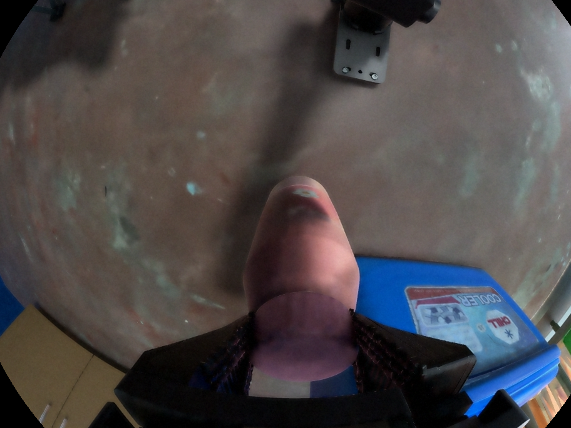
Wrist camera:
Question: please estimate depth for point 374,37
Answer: approx. 8.5 in

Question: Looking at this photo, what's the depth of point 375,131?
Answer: approx. 11.4 in

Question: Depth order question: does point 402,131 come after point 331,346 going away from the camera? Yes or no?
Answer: yes

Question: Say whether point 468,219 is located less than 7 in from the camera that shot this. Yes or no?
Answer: no

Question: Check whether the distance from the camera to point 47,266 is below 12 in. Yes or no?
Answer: no

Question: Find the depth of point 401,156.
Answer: approx. 11.8 in

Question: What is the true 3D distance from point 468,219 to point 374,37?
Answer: approx. 13.8 in

